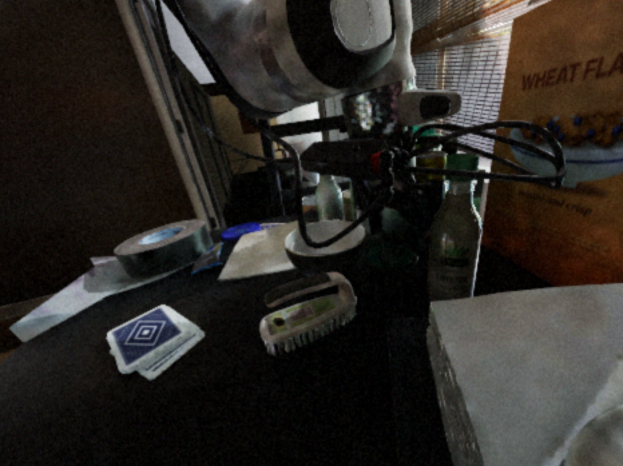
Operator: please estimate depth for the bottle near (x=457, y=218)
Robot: 22.7 centimetres
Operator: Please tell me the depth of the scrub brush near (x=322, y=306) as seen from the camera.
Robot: 26.5 centimetres
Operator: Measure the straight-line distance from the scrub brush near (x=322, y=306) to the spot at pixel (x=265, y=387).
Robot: 9.1 centimetres
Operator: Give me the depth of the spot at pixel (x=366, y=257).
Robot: 38.9 centimetres
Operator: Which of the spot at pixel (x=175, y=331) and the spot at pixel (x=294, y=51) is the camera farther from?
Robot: the spot at pixel (x=175, y=331)
